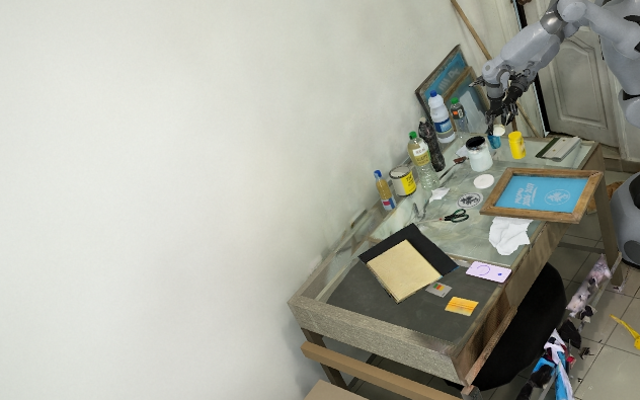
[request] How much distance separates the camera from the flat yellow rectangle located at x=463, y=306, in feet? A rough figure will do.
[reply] 8 feet
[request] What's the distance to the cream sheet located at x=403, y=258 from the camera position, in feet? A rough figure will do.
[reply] 9 feet
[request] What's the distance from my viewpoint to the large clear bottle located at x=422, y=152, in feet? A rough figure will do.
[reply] 9 feet
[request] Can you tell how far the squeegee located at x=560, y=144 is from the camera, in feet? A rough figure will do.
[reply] 9 feet
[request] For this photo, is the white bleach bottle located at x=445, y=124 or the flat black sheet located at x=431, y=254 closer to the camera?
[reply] The flat black sheet
